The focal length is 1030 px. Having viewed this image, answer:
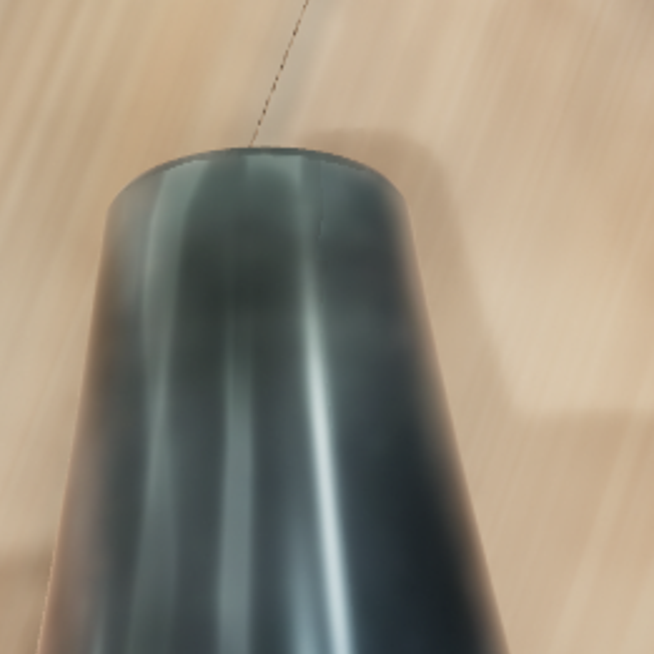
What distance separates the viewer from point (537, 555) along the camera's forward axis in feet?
0.805

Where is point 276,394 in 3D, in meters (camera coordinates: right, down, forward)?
(-0.006, 0.008, 0.127)

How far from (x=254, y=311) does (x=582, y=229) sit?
0.430ft

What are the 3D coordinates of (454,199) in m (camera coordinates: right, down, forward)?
(0.028, -0.029, 0.237)

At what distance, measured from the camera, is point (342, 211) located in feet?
0.463

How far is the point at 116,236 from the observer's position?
0.146 meters

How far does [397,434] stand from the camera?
0.430 feet

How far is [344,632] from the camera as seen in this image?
117 mm

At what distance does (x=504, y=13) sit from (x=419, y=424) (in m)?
0.134

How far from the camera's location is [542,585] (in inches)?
9.68

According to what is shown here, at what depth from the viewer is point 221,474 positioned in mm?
123

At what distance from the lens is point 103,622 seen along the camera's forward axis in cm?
12.1

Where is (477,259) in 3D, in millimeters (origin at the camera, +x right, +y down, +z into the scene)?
(33, -16, 239)

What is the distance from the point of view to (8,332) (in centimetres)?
22.2

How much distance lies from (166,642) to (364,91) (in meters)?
0.147

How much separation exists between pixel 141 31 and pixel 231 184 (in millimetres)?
100
